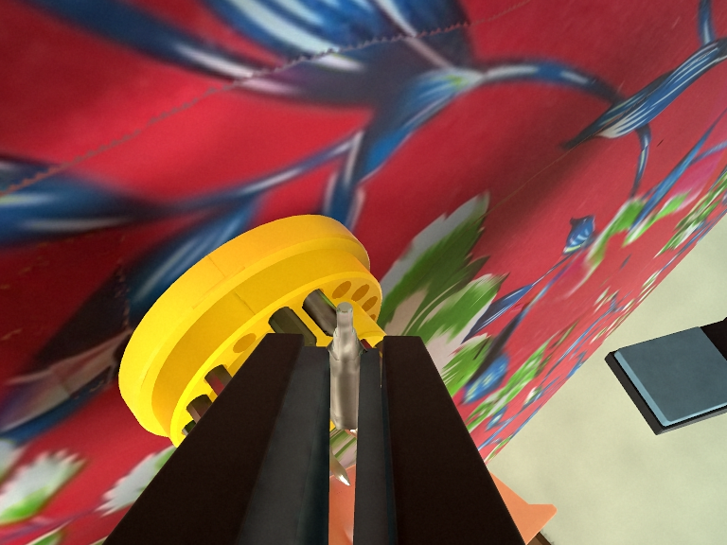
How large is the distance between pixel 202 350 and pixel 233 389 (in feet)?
0.174

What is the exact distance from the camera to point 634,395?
0.694 ft

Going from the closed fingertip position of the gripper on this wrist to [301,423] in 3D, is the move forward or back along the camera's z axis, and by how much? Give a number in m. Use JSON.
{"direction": "back", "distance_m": 0.022}

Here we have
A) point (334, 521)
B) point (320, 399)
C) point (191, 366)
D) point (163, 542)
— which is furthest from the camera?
point (334, 521)

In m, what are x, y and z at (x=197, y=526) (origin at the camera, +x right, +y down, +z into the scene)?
(-0.009, 0.014, 0.034)

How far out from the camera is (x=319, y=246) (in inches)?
4.56

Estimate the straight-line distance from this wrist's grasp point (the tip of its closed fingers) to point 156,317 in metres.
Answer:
0.048

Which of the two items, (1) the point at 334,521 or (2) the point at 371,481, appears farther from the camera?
(1) the point at 334,521

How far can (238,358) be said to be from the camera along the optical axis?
0.108 meters

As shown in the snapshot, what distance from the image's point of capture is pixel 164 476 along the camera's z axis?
0.039 metres

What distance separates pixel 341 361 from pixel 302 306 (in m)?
0.046

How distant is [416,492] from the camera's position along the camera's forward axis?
0.125 ft

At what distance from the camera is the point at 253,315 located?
0.104 m

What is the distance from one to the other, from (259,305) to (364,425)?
0.189 ft

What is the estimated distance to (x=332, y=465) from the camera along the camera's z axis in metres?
0.130

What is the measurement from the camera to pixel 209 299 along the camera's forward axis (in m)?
0.104

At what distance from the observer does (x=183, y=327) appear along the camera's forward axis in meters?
0.105

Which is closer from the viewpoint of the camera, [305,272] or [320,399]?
[320,399]

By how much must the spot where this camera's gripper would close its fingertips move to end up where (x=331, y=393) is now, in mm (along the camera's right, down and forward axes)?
(-1, -8, 1)

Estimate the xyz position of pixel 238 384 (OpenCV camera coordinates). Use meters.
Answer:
(-0.011, 0.010, 0.054)

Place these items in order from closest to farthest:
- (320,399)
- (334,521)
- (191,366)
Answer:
1. (320,399)
2. (191,366)
3. (334,521)

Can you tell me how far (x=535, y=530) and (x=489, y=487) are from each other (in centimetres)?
26.8

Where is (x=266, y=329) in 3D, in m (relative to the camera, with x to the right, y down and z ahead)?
(-0.017, 0.010, 0.108)

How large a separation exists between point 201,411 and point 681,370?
0.174m

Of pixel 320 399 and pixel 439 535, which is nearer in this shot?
pixel 439 535

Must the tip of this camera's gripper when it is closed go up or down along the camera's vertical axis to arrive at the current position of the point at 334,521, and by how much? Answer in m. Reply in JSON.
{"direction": "down", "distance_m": 0.072}

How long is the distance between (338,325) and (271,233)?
51 mm
